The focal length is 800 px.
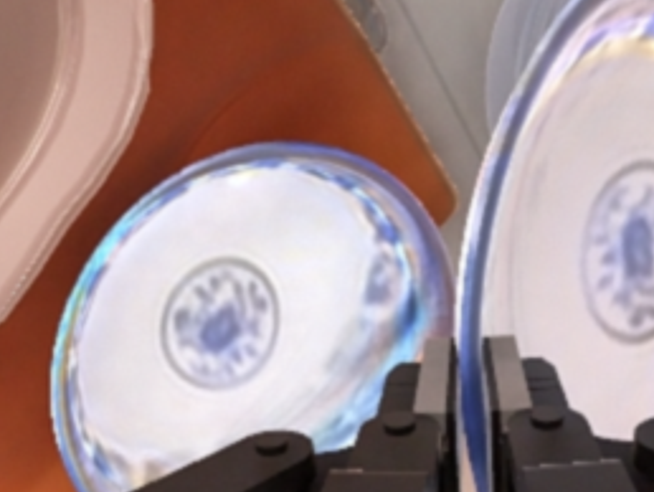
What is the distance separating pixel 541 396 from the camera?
0.431 feet

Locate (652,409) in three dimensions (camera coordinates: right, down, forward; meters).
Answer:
(0.096, 0.050, 0.221)

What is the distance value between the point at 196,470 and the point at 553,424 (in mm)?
51

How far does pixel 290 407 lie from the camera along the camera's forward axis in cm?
35.1

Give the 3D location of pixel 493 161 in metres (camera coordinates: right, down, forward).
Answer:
(0.029, -0.015, 0.135)

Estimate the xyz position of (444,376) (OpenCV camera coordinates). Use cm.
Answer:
(2.0, 2.2, 13.4)

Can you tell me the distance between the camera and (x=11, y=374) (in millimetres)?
292

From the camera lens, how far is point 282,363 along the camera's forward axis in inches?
13.63

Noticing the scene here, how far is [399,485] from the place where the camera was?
0.294 feet

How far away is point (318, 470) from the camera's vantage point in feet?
0.376

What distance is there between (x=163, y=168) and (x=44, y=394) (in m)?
0.101

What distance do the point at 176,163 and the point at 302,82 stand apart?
66mm

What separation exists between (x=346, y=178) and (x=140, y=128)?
0.083m

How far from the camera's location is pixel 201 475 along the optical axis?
106mm

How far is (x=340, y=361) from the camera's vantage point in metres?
0.358

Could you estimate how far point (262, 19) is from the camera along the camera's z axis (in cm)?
32.2
